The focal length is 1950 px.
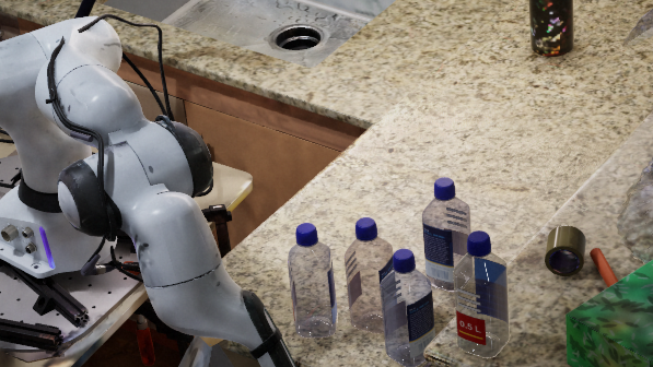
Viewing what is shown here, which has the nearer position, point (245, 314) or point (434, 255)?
point (245, 314)

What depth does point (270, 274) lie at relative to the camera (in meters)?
2.966

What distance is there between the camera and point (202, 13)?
3.917 m

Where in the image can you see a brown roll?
[567, 238]

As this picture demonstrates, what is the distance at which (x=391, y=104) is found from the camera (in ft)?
10.893

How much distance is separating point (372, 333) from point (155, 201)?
1.363ft

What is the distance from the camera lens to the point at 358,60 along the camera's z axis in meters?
3.443

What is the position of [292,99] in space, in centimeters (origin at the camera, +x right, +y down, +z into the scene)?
(-5.8, -14.4, 336.6)

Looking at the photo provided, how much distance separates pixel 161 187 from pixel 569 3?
0.998 m

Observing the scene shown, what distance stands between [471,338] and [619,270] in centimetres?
27.3

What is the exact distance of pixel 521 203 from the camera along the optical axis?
10.037 ft

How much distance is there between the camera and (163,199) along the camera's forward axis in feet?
8.575

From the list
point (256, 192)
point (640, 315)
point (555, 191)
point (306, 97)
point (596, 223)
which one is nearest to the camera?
point (640, 315)

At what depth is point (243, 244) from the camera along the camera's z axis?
3.035 metres

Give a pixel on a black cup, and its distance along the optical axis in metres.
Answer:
(550,40), 3.376 metres

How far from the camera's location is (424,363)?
277.1 centimetres

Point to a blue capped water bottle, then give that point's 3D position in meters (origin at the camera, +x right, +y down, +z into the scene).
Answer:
(305,302), at (-0.030, 0.169, 2.791)

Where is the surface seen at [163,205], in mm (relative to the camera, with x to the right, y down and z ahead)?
(-217, 30, 2603)

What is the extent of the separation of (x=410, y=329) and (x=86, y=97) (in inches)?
21.64
